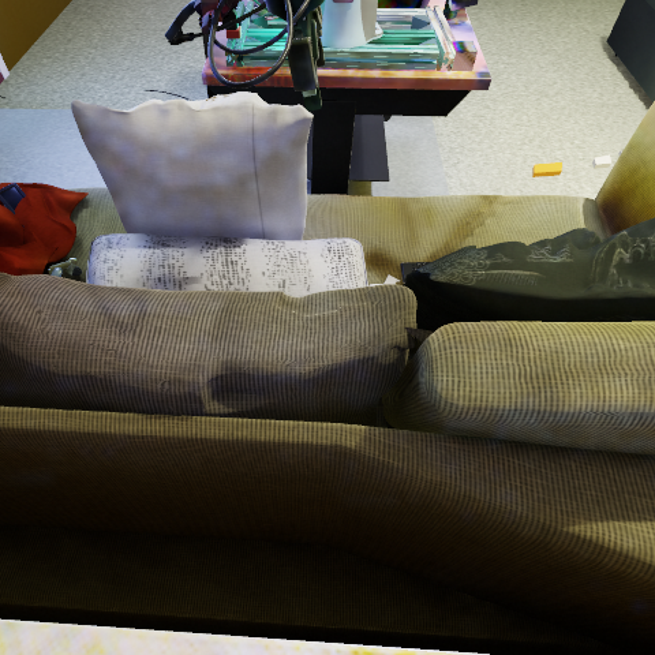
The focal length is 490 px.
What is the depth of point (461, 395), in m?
0.455
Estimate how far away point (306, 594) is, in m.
0.842
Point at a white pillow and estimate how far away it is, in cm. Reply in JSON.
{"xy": [239, 190], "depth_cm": 90.1}
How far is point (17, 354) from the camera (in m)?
0.556
